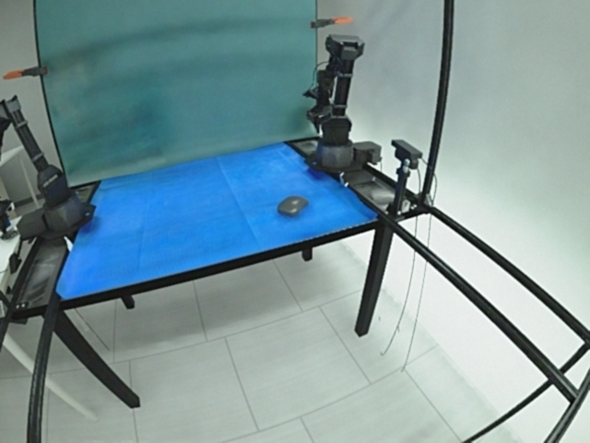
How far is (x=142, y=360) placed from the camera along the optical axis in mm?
1115

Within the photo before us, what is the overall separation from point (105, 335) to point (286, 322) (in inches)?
38.50

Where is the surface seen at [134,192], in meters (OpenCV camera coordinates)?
(-0.591, -0.107, 0.935)

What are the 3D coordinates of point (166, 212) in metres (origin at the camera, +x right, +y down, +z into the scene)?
(-0.390, -0.027, 0.808)

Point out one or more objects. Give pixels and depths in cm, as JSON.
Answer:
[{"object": "mouse", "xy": [283, 208], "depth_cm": 76.5}]

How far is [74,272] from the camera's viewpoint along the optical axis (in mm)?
573

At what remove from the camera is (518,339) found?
1.265 ft

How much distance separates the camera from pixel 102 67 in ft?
2.72

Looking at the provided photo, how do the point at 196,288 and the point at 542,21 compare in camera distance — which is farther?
the point at 196,288

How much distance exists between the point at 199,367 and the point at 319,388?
1.748 feet

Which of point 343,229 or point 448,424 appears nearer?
point 343,229

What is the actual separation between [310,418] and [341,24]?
6.049 feet

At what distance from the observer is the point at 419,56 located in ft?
2.94

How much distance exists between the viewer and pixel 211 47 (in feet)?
3.20

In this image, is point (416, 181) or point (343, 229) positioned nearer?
point (343, 229)

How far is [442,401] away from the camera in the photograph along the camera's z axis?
0.93 m

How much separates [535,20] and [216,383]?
66.96 inches

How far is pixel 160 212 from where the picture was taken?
0.81 metres
